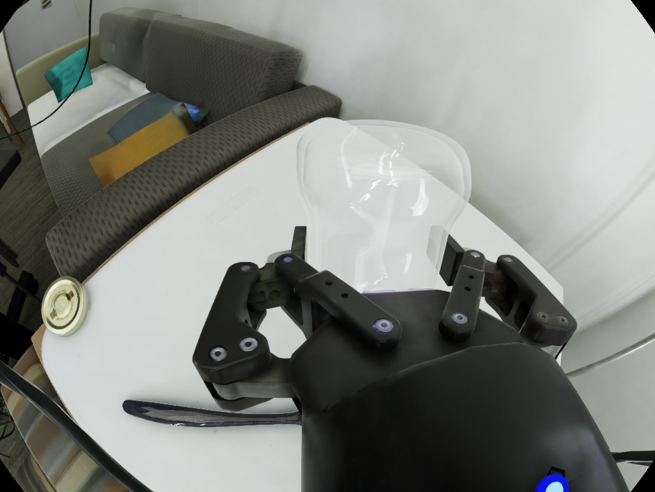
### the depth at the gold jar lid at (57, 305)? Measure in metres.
0.174 metres

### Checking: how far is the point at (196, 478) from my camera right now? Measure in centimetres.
14.8 centimetres

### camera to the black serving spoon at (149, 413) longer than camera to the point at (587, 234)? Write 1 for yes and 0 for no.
0

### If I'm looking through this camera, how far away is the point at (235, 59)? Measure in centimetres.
51.9 centimetres

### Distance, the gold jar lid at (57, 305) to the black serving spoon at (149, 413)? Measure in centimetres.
15.4 centimetres

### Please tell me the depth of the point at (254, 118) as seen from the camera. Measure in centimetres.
50.8 centimetres

